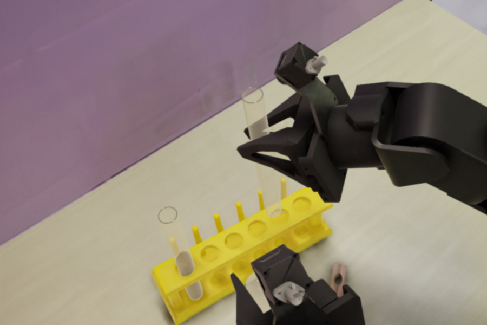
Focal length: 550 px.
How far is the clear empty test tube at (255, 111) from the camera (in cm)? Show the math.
Real size ≈ 1.9 cm
Endpoints: (245, 114), (266, 110)
Apparent size = √((266 − 245)² + (114 − 110)²) = 21 px
Distance = focal length × real size ÷ apparent size = 550 × 1.9 ÷ 21 = 49.8 cm
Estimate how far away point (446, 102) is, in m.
0.442
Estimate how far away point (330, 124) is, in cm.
47.3
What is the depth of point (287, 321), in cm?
35.8
